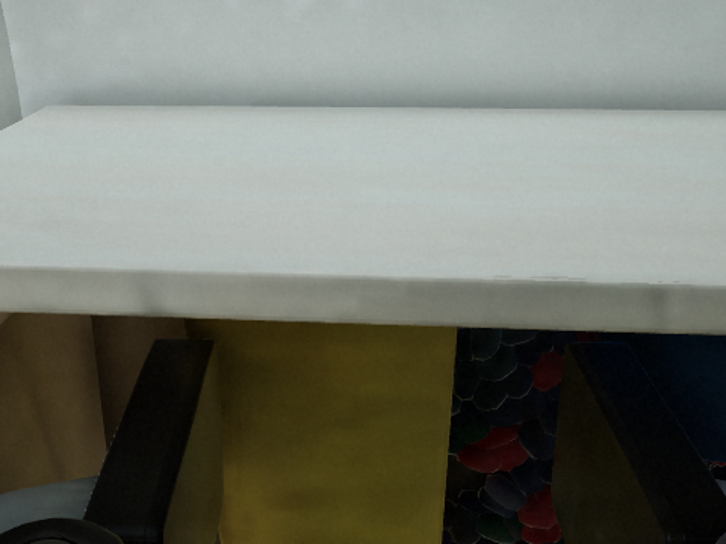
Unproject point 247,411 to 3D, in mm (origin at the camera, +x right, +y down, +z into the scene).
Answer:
(-14, 17, 121)

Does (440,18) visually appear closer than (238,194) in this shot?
No

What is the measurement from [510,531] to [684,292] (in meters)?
0.080

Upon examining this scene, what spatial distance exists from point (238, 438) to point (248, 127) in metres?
0.038

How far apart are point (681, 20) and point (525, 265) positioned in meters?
0.064

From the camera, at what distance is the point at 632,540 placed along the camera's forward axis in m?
0.091

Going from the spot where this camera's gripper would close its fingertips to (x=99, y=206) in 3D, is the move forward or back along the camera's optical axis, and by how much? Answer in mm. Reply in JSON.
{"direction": "back", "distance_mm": 29}

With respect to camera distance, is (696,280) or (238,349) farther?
(238,349)

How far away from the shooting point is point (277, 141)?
115 millimetres

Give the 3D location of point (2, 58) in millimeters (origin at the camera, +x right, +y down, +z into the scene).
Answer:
(-49, -29, 137)

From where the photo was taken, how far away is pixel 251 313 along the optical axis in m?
0.078

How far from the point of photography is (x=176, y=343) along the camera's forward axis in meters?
0.112

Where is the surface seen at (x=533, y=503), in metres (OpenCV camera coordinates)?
(0.024, 0.032, 0.143)

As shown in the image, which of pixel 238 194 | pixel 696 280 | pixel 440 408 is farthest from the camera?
pixel 440 408

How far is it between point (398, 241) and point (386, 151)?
1.16 inches

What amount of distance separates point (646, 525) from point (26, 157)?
0.235 feet

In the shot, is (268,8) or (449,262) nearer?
(449,262)

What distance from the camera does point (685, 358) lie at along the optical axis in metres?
0.120

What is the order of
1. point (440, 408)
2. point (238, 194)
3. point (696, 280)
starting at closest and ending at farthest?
point (696, 280) → point (238, 194) → point (440, 408)

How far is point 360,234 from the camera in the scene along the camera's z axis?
0.084 meters

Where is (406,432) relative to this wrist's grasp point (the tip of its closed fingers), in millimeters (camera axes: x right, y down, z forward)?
(2, 2, 1)

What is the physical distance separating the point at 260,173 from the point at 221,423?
36 mm

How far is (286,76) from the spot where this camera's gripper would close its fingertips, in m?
0.046

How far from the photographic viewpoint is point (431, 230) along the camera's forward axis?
3.36 inches

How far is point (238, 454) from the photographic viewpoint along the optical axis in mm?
127

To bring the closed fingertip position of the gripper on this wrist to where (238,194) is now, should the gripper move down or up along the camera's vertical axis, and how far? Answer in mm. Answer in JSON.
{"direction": "up", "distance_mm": 24}

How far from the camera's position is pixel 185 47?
13.3 cm
